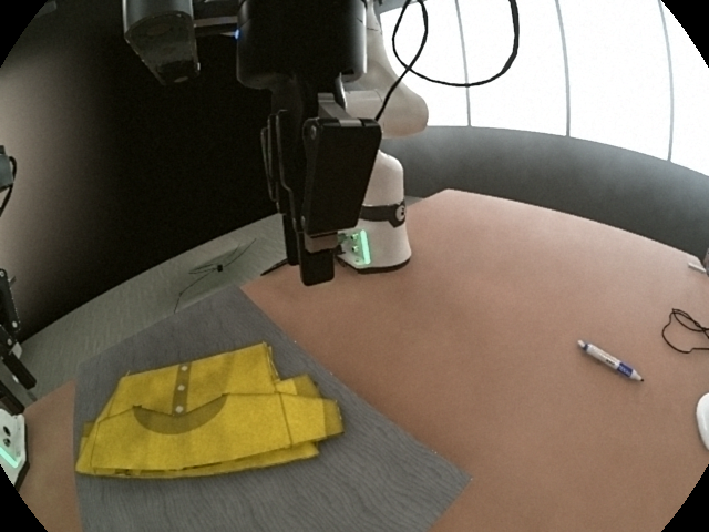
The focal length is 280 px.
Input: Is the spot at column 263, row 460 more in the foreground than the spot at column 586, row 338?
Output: Yes.
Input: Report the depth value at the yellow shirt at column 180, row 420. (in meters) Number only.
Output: 0.22
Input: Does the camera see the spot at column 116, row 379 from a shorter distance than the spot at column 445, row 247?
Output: Yes.
